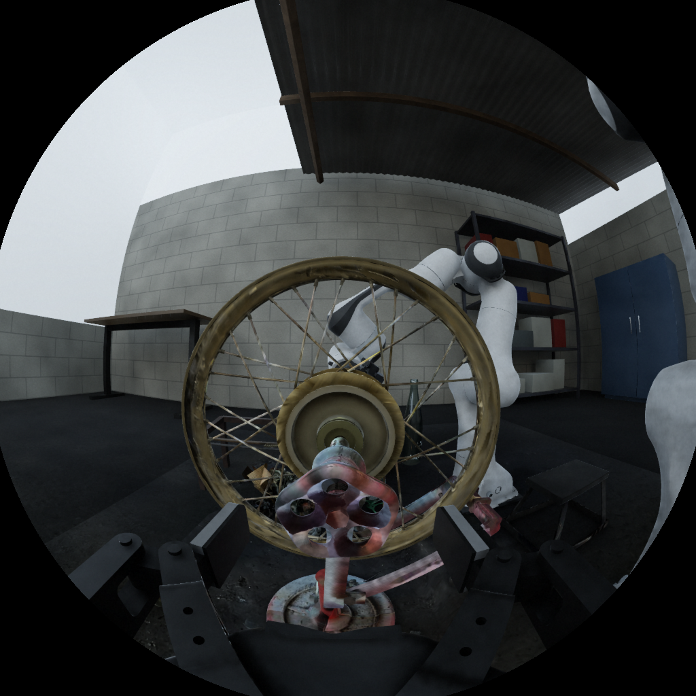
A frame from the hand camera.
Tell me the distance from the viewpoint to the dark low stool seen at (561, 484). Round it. 32 cm.
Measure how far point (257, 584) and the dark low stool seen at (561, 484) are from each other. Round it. 65 cm.
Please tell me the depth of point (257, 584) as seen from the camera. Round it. 31 cm.
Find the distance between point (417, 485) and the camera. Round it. 69 cm.
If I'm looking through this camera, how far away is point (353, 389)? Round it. 23 cm.
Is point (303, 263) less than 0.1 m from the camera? No.
